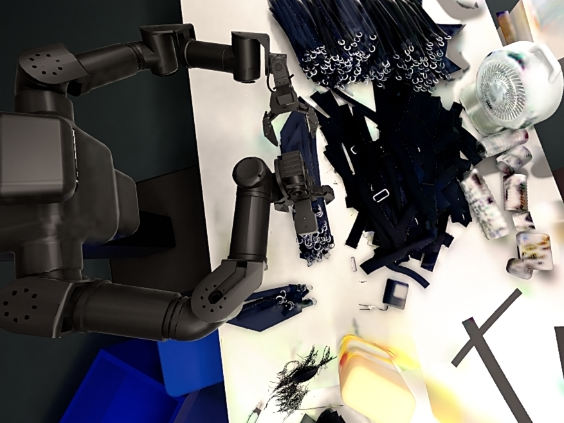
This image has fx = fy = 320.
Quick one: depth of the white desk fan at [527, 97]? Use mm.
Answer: Approximately 912 millimeters
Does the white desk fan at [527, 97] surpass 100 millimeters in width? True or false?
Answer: True
